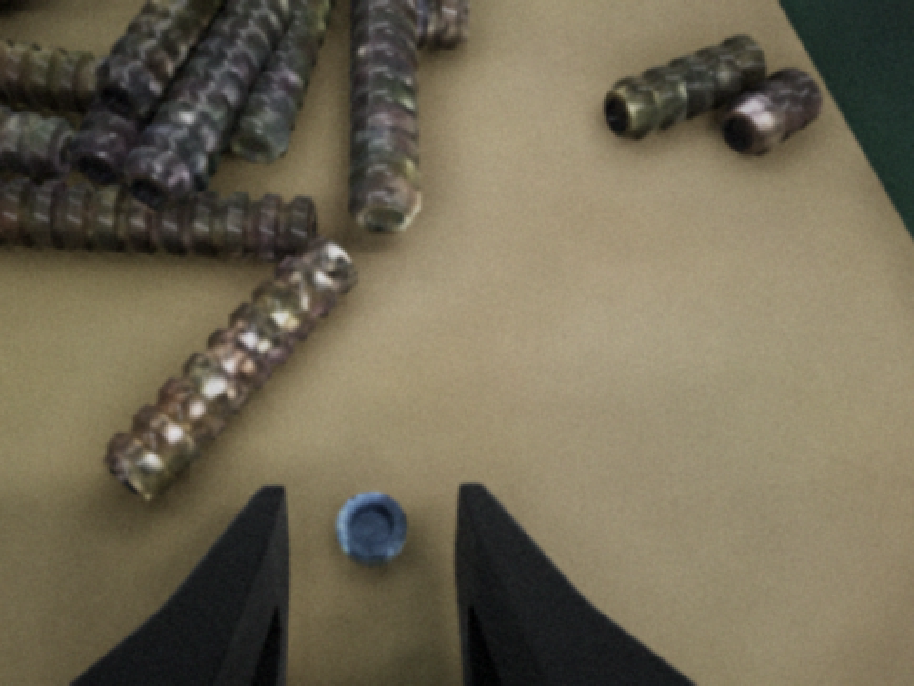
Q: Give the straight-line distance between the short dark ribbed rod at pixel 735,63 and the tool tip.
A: about 0.112 m
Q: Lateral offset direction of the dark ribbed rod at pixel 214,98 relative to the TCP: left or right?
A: left
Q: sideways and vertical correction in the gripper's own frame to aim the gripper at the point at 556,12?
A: 0.040 m right, 0.040 m up
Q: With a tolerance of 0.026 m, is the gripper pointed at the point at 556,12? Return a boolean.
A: false
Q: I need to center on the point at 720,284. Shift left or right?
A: right
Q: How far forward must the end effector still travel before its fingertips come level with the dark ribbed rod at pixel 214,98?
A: about 0.063 m
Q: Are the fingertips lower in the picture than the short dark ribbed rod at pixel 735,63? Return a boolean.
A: true
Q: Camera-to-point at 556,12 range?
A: about 0.187 m
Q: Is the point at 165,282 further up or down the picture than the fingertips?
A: up
